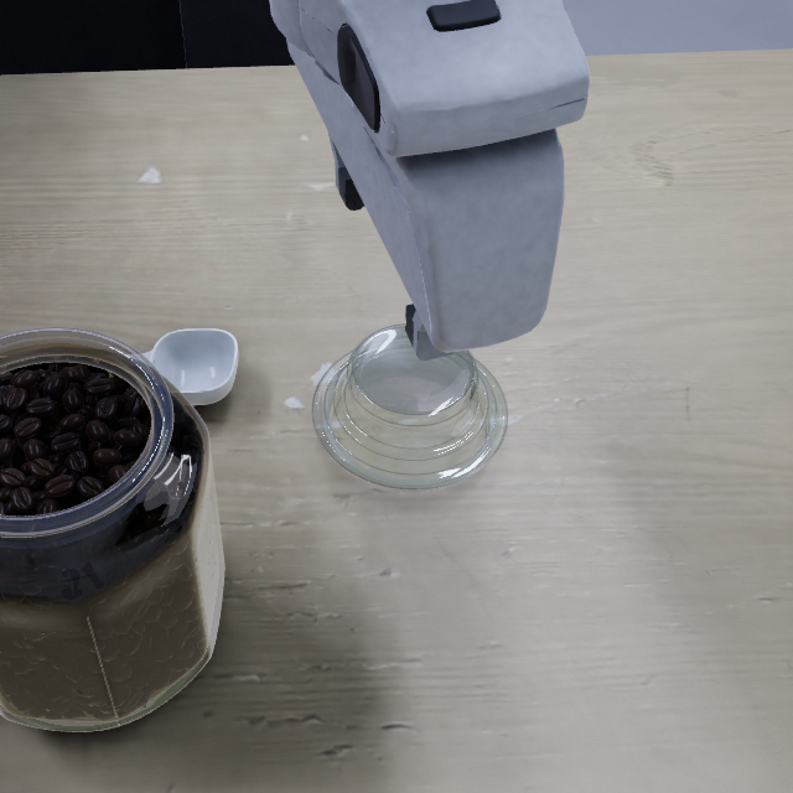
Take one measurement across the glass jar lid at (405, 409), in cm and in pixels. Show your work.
Real span ≈ 8.2 cm
Edges: (350, 351), (469, 477)
Span in the image = √((469 - 350)² + (477 - 351)²) = 173 px
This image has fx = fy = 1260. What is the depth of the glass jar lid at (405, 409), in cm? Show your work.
Distance = focal length · real span / span in the image = 1260 · 8.2 / 173 = 59.7 cm
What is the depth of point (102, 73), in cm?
81.0
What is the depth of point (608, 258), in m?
0.72
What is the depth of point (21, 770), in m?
0.51
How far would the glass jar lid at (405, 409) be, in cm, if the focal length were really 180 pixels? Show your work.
Distance = focal length · real span / span in the image = 180 · 8.2 / 173 = 8.5 cm
